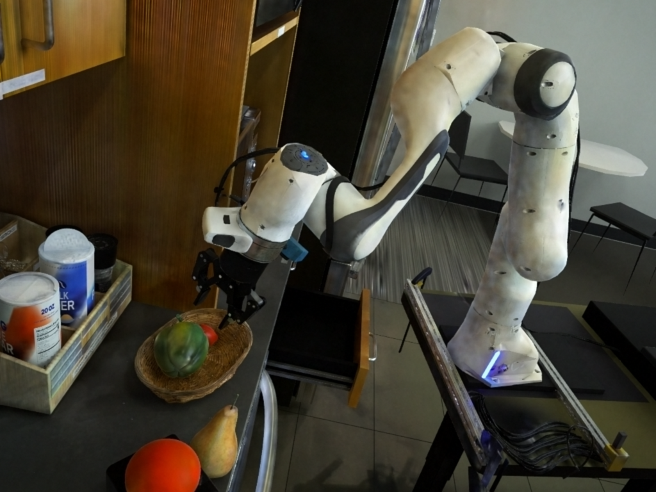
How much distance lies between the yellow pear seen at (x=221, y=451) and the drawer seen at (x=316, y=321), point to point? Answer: about 606 mm
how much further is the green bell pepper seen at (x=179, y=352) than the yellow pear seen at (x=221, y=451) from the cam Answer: about 115 mm
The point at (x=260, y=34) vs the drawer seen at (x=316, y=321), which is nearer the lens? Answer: the point at (x=260, y=34)
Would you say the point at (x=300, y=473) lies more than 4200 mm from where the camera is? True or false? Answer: false
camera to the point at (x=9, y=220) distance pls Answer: about 937 mm
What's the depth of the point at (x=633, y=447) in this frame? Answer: about 1071 mm
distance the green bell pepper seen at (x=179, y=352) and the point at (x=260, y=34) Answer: about 552 mm
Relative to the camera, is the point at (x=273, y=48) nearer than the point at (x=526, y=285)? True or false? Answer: false
